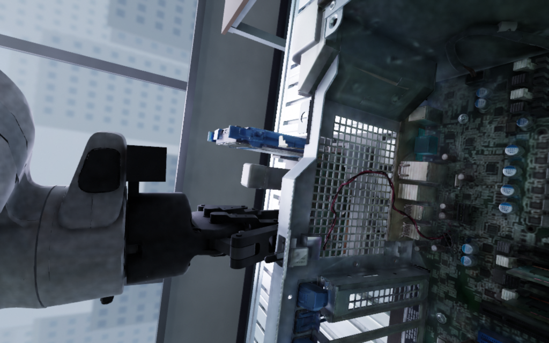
- distance camera the green ram stick at (536, 277)
(in centimeters)
- 14.9 cm
- If you stretched a string from the point at (339, 301) straight to the green ram stick at (536, 277), how long would it be (centimeters)?
- 11.5 cm
- Give me the range from the camera to the point at (538, 185). (in centimeters)
- 17.3 cm
- Which of the point at (468, 87) or the point at (501, 277) is the shorter distance from the camera?
- The point at (501, 277)
- between the point at (502, 106) and the point at (424, 125) which is further from camera
- The point at (424, 125)
- How far does the point at (142, 162) lie from the point of view of this shot (centimeters)?
- 17.8 cm
- What depth would a depth sensor at the camera report for the point at (339, 301) (centimeters)?
- 18.1 cm
